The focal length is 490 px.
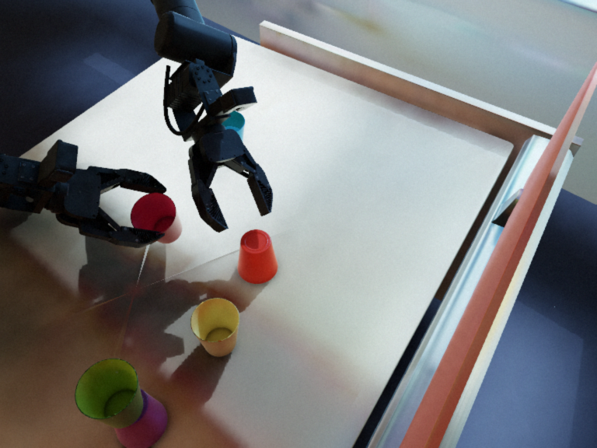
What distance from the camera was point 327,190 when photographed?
103.2 centimetres

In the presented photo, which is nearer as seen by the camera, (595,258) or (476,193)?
(476,193)

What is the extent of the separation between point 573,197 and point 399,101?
4.019ft

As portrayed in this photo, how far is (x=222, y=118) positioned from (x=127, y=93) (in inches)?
22.06

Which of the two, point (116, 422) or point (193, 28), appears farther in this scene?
point (193, 28)

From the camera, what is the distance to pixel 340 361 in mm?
801

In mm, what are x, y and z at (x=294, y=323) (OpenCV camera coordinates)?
(-7, 172, 840)

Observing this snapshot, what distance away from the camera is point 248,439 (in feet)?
2.372

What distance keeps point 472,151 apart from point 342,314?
52.8 cm

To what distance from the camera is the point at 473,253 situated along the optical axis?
0.884 m

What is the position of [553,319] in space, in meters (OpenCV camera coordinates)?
(0.881, 0.328, 1.681)

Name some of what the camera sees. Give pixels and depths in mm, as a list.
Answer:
- red plastic cup (255, 252): 832 mm
- green plastic cup (102, 402): 661 mm
- crimson plastic cup (155, 216): 867 mm
- yellow plastic cup (211, 313): 798 mm

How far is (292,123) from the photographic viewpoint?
1163 millimetres

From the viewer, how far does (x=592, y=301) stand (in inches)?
68.07

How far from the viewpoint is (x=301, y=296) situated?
87.4 centimetres

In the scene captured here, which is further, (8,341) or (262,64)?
(262,64)

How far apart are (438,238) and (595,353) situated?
103.2 cm

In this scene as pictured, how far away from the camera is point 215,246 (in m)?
0.936
